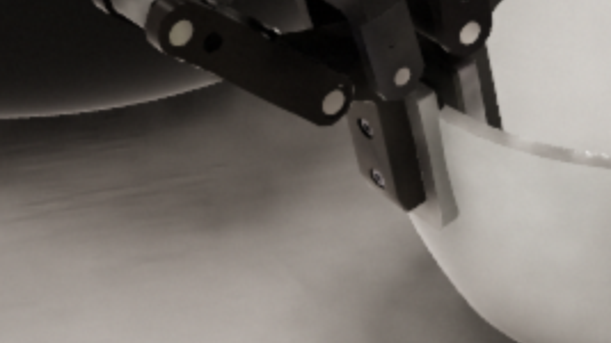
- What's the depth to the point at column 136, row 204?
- 128 cm
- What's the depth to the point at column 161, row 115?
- 131 cm
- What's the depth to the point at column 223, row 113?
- 131 cm
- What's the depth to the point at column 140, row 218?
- 127 cm
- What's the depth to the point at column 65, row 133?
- 130 cm
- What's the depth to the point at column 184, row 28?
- 112 cm
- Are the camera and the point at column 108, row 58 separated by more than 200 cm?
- No
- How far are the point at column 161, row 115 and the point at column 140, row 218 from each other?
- 4 cm
